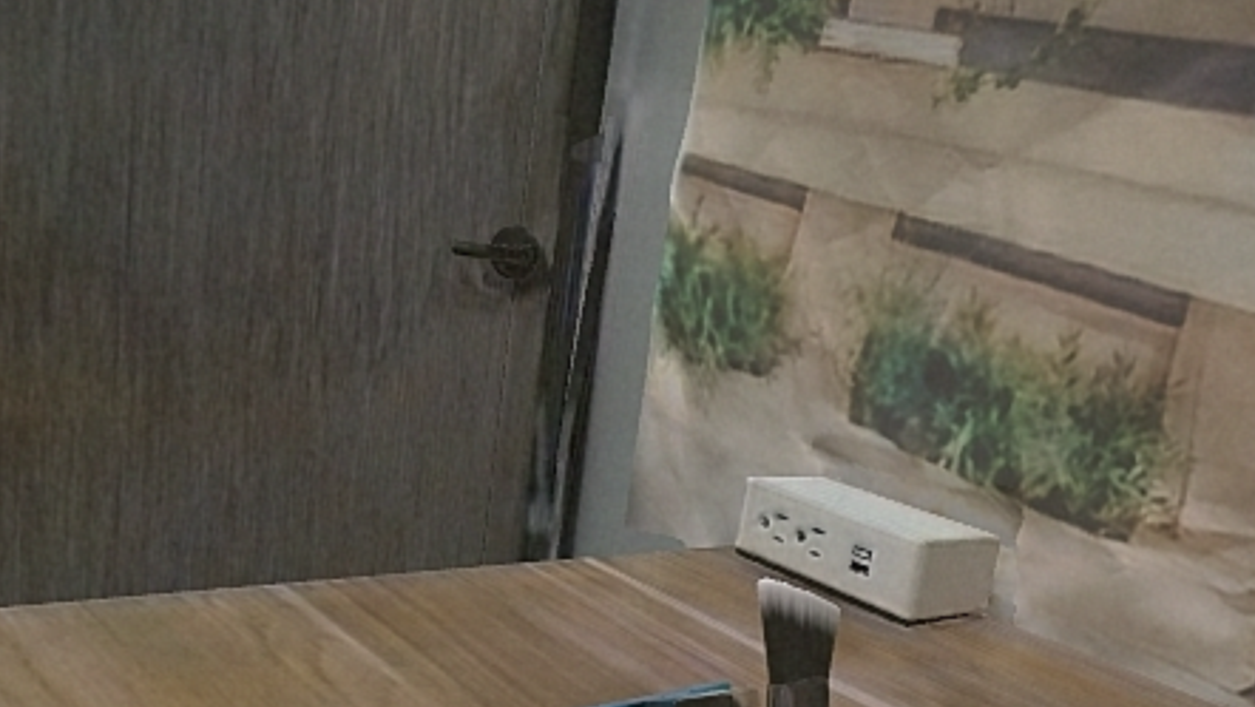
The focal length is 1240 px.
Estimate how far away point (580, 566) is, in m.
0.667
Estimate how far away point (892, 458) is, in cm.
75.0
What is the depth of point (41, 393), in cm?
161.5
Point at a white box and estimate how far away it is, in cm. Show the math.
Location: (856, 555)
Edges: (741, 509), (990, 594)
Size in pixels = sqrt((990 - 741)^2 + (594 - 509)^2) = 263 px
Real size: about 15.4 cm
Distance from the camera = focal length * real size / size in pixels = 1240 * 15.4 / 263 = 72.6 cm
